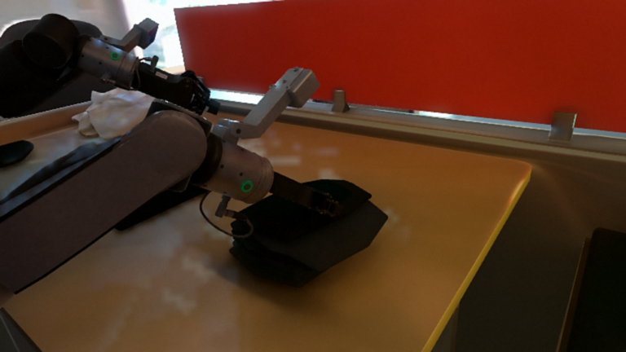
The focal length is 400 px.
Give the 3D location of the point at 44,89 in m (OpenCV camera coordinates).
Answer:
(-0.429, -0.139, 0.635)

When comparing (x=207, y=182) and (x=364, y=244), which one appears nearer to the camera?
(x=207, y=182)

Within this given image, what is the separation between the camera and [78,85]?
2.004m

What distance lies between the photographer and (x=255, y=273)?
604 millimetres

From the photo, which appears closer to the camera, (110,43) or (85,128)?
(110,43)

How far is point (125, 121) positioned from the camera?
1.380m

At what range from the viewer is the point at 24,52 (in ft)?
2.019

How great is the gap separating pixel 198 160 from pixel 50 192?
11.0 centimetres

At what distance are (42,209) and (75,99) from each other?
2060 millimetres

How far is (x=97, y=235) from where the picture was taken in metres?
0.311

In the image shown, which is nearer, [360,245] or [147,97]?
[360,245]

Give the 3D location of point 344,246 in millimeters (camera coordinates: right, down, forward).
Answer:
(43, 97, 546)

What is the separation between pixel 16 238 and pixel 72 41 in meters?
0.430

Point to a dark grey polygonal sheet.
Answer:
(320, 247)

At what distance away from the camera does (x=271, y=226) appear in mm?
561

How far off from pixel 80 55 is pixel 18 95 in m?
0.135

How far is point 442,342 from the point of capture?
3.783 ft

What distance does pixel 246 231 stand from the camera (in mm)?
593
